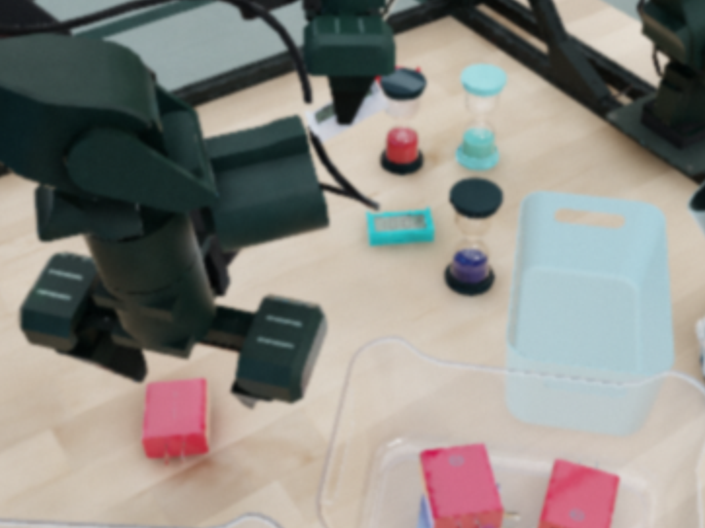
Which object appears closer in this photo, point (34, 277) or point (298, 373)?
point (298, 373)

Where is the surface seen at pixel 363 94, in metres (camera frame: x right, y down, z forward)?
(0.008, -0.128, 0.717)

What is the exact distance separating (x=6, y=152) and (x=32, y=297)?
17.6 cm

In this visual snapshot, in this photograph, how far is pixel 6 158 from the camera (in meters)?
0.448

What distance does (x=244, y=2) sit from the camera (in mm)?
518

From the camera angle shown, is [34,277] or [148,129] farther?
[34,277]

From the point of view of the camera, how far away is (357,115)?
2.440 ft

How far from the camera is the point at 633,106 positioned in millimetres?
1036

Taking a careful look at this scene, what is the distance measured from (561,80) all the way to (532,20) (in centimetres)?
12.9

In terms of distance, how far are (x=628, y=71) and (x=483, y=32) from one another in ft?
0.632

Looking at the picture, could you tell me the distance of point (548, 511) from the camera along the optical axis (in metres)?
0.665

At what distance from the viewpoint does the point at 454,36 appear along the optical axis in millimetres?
1195

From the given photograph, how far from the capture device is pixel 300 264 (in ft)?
2.961

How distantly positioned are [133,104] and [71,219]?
0.254 feet

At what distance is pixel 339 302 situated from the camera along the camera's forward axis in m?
0.865

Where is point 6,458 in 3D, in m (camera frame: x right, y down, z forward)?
(-0.267, 0.151, 0.752)
